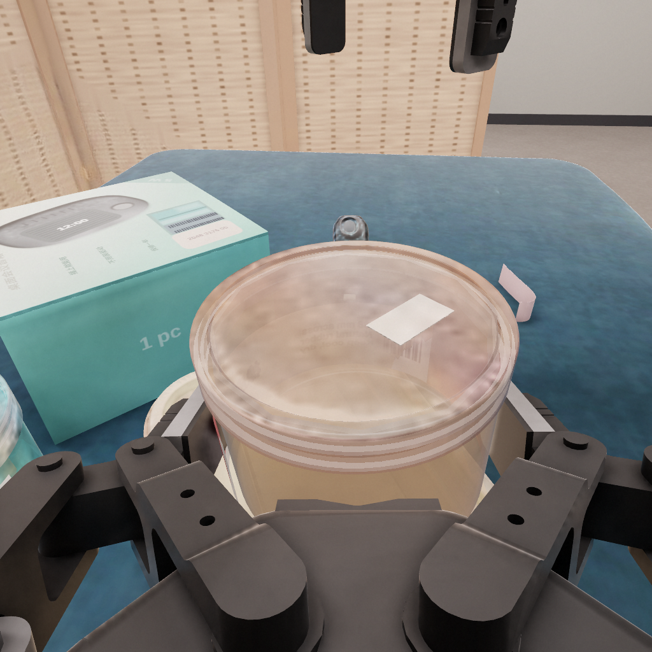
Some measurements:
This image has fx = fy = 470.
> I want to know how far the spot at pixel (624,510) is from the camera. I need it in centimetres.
9.7
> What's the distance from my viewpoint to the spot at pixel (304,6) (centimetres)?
22.9
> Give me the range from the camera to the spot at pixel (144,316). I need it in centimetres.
28.5
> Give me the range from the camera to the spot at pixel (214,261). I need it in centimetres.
29.6
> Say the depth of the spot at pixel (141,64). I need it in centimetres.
100.8
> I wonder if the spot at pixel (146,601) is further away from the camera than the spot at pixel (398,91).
No.
